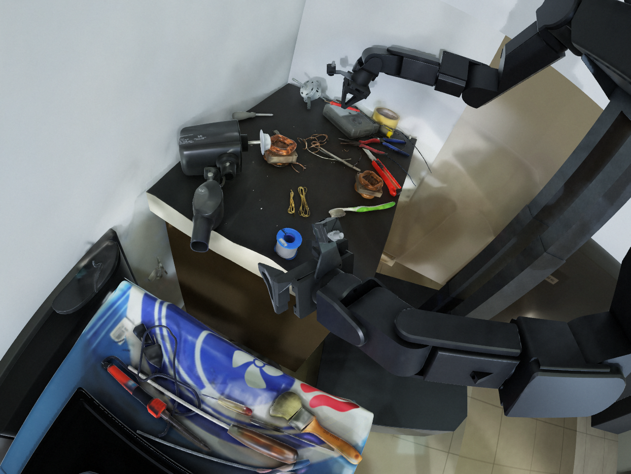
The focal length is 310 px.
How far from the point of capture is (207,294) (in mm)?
942

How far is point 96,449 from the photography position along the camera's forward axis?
0.307m

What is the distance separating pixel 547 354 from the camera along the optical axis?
24.8cm

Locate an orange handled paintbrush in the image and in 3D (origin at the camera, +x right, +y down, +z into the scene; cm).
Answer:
(298,421), at (-2.8, 29.9, 44.1)

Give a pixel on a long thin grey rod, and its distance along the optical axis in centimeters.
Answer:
(174, 446), 36.9 centimeters

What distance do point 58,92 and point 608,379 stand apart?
2.605ft

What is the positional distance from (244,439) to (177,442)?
112mm

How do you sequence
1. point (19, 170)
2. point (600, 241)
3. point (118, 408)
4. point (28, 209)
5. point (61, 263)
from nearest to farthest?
point (19, 170), point (28, 209), point (118, 408), point (61, 263), point (600, 241)

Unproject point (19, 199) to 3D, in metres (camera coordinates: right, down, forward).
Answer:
(-0.447, -0.056, 0.313)

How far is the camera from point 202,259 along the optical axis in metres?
0.791

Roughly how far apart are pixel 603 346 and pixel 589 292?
3.990 feet

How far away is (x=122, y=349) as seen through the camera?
44.4 centimetres

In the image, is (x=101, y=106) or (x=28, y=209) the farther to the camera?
(x=101, y=106)

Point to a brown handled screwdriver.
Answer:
[239, 433]

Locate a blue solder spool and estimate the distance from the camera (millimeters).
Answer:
(286, 250), 582 millimeters

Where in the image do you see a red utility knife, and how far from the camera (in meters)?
[394,184], 0.833 meters

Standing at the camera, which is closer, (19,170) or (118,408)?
(19,170)

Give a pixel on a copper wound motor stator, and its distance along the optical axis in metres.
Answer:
(370, 180), 0.799 metres

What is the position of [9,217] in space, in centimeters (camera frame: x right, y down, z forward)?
(-46.2, -2.9, 30.3)

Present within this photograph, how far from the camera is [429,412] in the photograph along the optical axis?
0.922 m

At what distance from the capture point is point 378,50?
2.405 ft

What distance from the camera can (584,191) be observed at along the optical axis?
0.411 m

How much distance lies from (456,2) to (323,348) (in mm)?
1195
